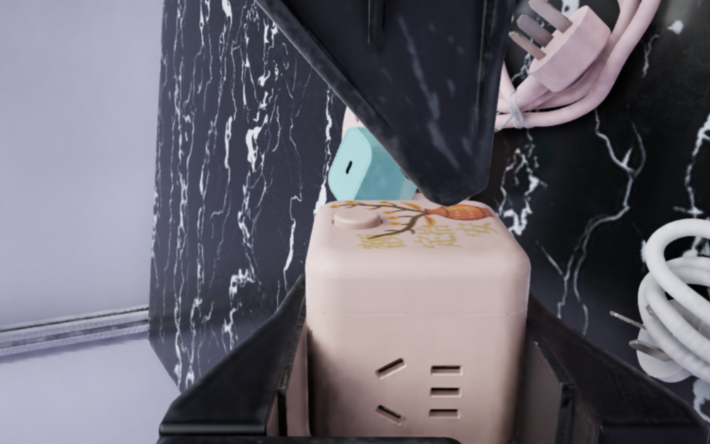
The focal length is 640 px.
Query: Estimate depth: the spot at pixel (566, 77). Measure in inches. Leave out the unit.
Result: 10.9
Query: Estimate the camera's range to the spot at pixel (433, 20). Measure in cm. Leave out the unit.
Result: 12.0
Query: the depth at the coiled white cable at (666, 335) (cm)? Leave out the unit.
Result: 23.7
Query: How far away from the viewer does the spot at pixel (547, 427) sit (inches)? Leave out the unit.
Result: 5.9
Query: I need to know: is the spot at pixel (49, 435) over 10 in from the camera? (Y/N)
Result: Y
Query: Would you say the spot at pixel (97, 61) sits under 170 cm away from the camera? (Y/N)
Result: Y
